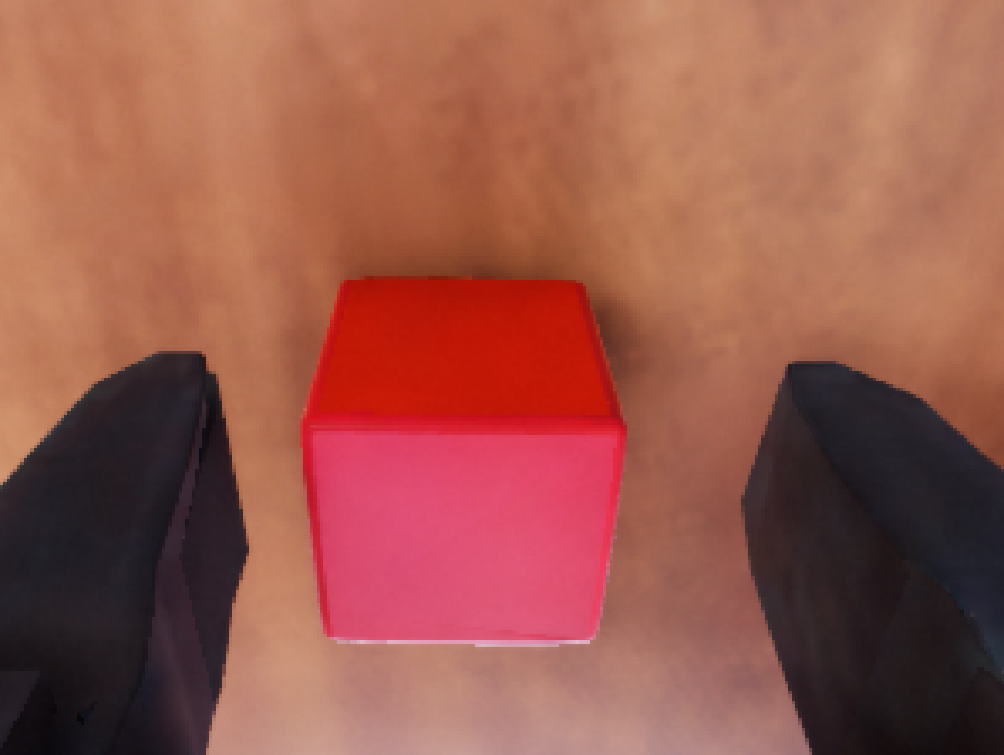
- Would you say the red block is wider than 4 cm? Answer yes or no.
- No
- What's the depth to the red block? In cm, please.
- 7.5 cm
